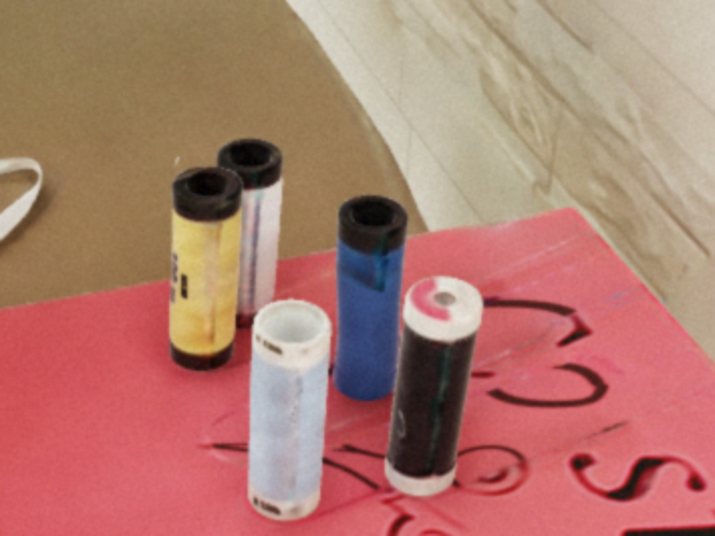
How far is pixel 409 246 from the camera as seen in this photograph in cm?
45.8

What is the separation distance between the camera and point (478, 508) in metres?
0.363

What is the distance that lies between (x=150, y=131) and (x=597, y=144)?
20.4 cm

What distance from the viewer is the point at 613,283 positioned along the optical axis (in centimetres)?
44.8

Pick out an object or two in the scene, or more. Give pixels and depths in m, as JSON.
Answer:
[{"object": "light blue thread spool", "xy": [284, 373], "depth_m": 0.327}, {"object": "dark blue thread spool", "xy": [369, 343], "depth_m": 0.382}, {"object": "yellow thread spool", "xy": [212, 325], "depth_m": 0.392}, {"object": "black thread spool", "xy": [440, 351], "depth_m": 0.337}]

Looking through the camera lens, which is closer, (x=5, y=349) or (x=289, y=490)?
(x=289, y=490)

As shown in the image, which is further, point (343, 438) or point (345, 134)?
point (345, 134)

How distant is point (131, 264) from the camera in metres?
0.513

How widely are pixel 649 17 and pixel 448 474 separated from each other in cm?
29.2

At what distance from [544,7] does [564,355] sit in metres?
0.304

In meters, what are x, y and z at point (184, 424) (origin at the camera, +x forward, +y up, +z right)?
(0.383, -0.042, -0.047)

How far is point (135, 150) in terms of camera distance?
58.5cm

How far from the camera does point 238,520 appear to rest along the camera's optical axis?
0.355m

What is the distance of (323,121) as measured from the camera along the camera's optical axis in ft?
2.042

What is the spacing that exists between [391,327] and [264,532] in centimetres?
6.7

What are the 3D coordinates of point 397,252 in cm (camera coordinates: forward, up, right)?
(36.9, 0.4, 1.0)

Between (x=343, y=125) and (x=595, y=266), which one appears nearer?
(x=595, y=266)

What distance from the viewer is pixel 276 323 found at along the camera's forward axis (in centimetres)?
33.9
